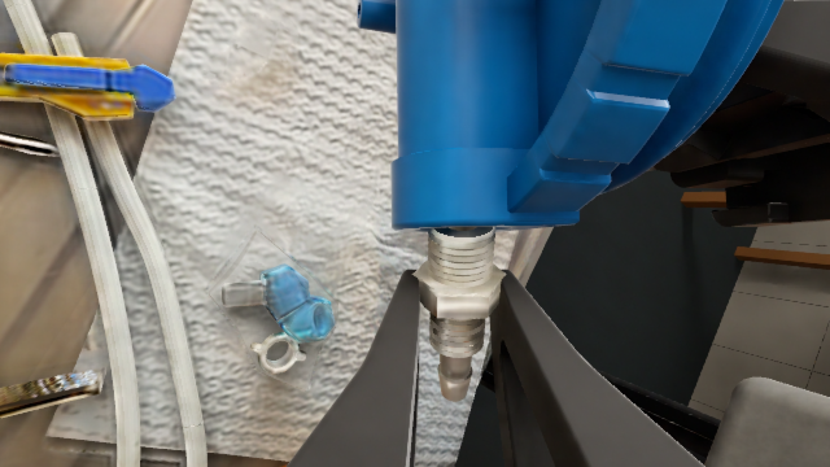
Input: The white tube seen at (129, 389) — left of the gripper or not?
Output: Yes.
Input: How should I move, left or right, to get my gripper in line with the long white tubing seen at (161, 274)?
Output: Easy: left.
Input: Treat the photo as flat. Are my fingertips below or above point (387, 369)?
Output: The fingertips appear above point (387, 369) in the photo.
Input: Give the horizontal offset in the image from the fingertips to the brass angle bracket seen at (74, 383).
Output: Roughly 0.148 meters left for the brass angle bracket seen at (74, 383).
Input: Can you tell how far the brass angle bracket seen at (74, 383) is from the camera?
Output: Roughly 0.190 meters.
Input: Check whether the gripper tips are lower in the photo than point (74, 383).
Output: No.
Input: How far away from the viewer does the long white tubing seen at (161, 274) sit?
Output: Depth: 0.207 meters.
